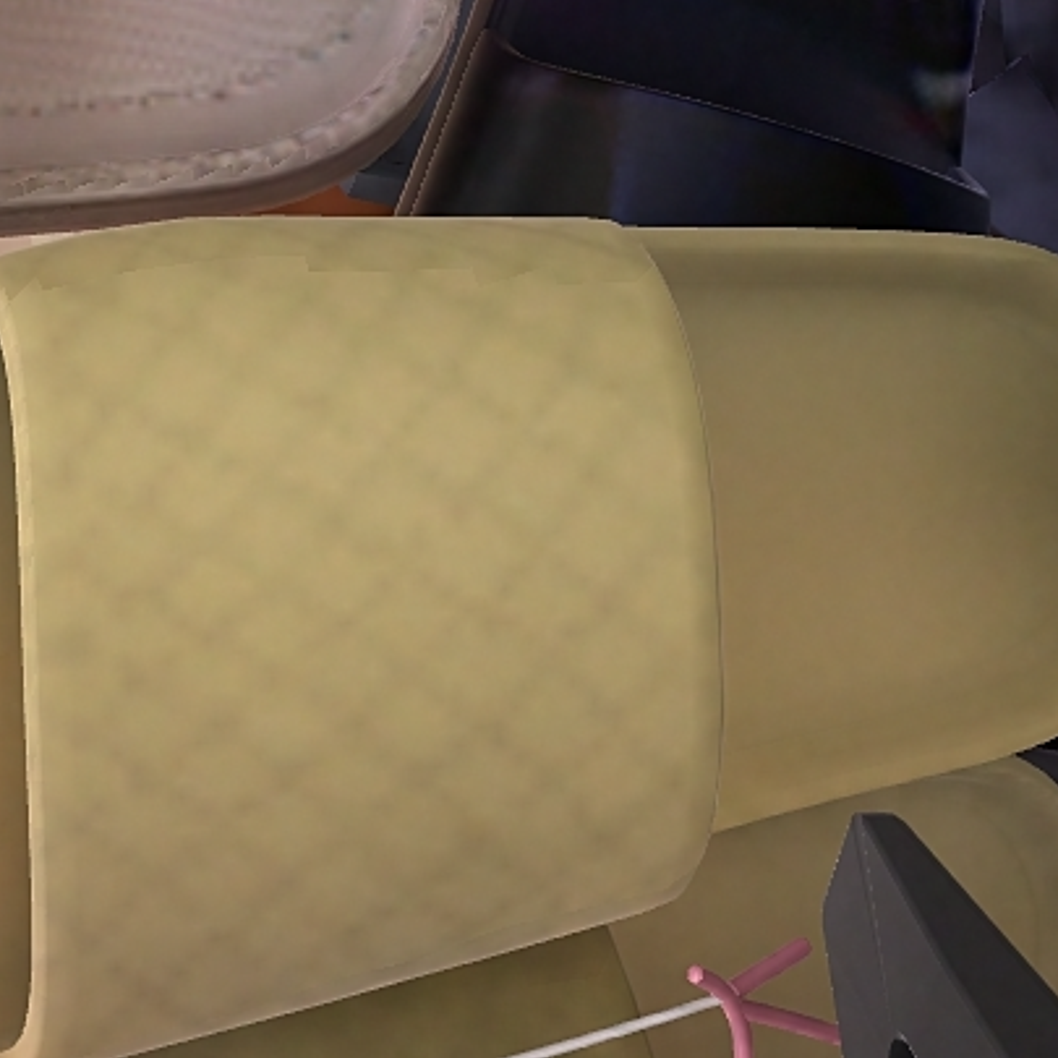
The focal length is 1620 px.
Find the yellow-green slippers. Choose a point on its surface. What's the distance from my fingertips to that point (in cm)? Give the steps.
Where the fingertips would meet: at (255, 855), depth ≈ 12.4 cm
Yellow-green slippers: at (239, 761), depth ≈ 17.7 cm
Ahead = object depth - fingertip depth = 17.7 - 12.4 = 5.3 cm
Right of the fingertips ≈ -0.4 cm
Down from the fingertips ≈ 0.8 cm
Straight-line distance = √(ahead² + right² + down²) = √(5.3² + (-0.4)² + 0.8²) = 5.4 cm
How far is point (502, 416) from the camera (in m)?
0.182
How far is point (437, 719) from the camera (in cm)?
17.9
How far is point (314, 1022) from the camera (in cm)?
21.3
